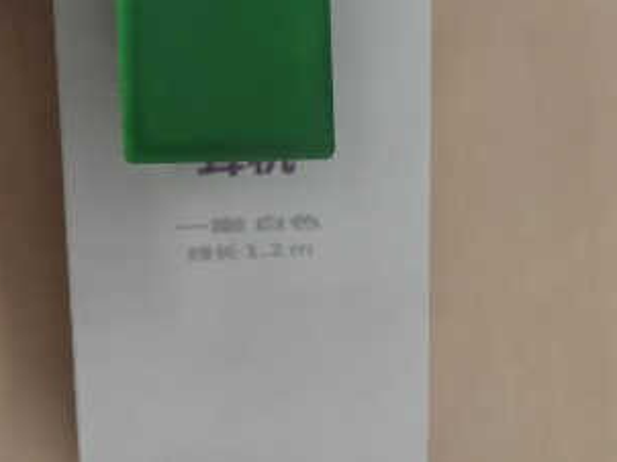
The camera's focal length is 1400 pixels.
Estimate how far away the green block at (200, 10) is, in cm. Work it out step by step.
Real size ≈ 2.8 cm
Opposite edges: (116, 13), (330, 6)
Size in pixels = √((330 - 116)² + (13 - 6)²) = 214 px
Distance = focal length × real size / size in pixels = 1400 × 2.8 / 214 = 18.3 cm
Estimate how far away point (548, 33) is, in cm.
33.0
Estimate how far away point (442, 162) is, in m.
0.339
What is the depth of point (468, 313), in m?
0.349
